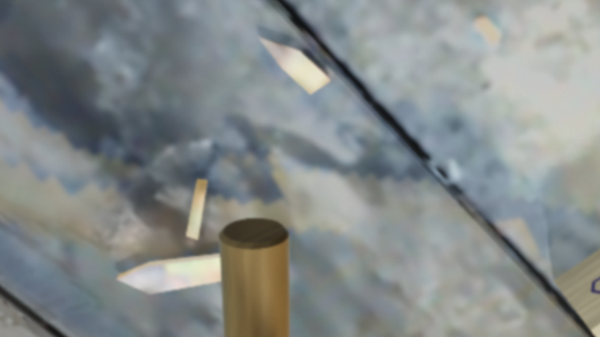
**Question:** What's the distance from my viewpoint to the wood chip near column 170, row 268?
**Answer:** 165 millimeters

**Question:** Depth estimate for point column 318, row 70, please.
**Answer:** 150 millimeters

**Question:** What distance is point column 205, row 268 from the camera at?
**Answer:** 165 millimeters

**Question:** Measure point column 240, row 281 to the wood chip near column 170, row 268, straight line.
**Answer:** 59 millimeters

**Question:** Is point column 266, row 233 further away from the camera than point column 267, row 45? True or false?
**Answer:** false

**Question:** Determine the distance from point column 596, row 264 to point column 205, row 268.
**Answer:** 98 millimeters

